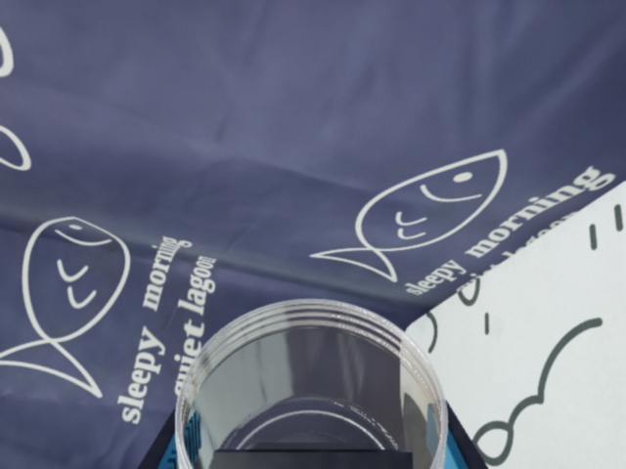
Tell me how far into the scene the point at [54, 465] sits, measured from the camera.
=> 474 millimetres
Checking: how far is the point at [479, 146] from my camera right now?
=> 364 millimetres
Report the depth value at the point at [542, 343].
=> 453 millimetres
